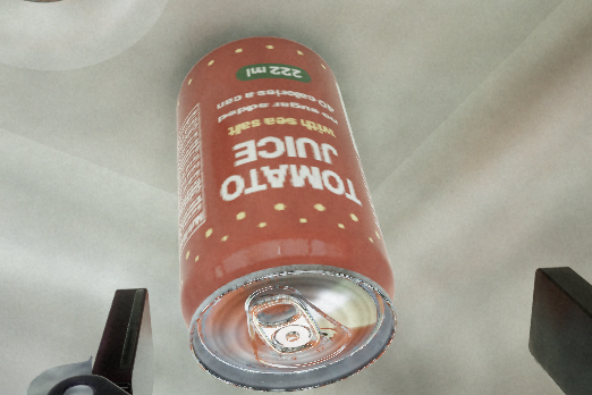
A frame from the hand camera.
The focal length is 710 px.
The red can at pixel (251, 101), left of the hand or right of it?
Left, judging by the image.
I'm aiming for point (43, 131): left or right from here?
Left, as far as I can tell.
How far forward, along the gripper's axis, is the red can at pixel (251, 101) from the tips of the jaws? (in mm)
51 millimetres forward.
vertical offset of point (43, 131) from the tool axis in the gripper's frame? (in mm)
You'd move 16 millimetres up.
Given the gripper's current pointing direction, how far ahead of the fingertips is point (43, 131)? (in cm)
Looks like 10.3 centimetres.
